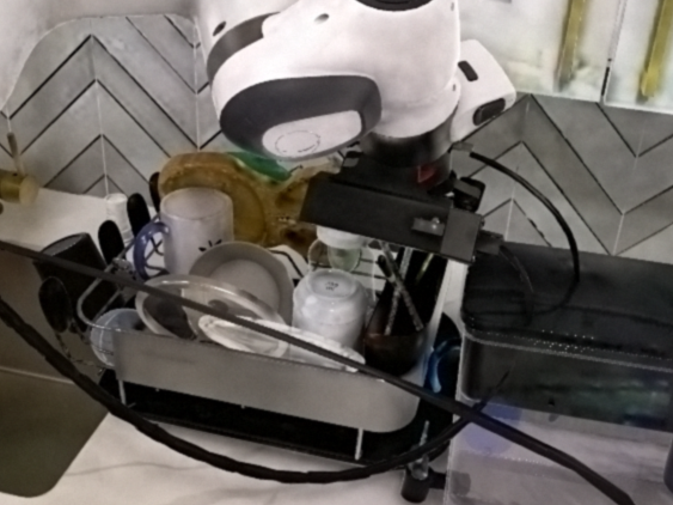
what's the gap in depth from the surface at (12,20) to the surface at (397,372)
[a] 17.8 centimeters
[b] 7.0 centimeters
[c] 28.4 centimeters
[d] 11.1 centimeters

c

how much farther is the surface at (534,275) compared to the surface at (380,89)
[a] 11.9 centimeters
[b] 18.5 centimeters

a

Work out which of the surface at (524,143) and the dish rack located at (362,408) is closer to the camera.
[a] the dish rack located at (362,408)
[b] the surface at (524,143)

a

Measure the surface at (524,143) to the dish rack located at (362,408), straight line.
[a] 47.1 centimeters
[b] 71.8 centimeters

a

